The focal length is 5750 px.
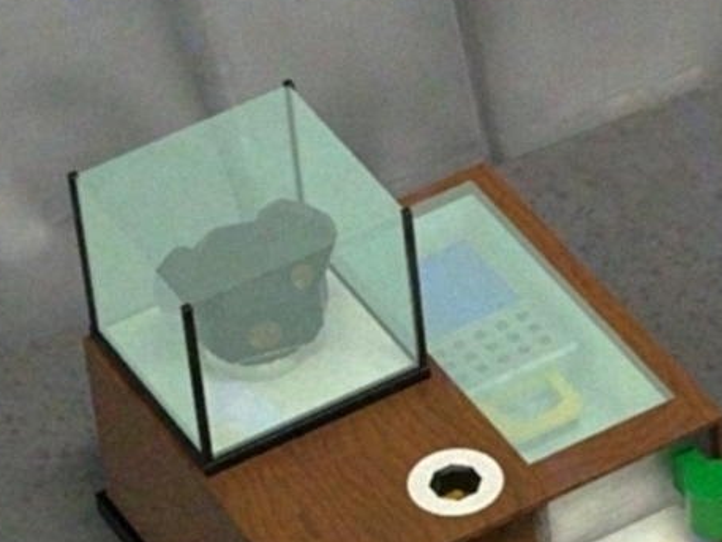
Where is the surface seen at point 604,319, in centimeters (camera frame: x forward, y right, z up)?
(185.1, 7.8, -1.6)

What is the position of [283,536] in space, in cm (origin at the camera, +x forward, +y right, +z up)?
(178.9, -2.4, -8.2)

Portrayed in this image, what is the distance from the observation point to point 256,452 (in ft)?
5.958

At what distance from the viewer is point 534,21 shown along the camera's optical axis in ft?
6.716

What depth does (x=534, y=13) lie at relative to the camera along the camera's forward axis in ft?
6.708

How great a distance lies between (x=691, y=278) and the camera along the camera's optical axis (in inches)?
78.07

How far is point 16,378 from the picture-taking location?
1974mm

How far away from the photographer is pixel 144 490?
1871mm

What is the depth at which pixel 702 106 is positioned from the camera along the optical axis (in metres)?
2.051

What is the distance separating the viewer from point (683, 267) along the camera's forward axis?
198.8cm

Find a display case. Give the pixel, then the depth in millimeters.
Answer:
(506, 514), 1788 millimeters
